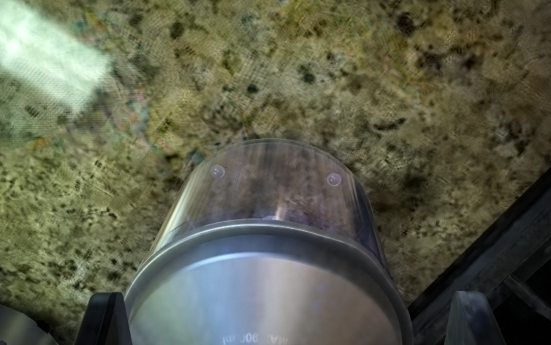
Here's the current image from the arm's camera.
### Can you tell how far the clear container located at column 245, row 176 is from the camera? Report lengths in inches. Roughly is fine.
13 inches

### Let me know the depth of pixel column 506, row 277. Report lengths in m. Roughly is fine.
0.40 meters

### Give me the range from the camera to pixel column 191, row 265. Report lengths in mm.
278 millimeters

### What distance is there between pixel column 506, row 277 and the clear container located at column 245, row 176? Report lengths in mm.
177 millimeters

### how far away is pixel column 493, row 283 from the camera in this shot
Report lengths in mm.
401 millimeters

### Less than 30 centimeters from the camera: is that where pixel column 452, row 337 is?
yes

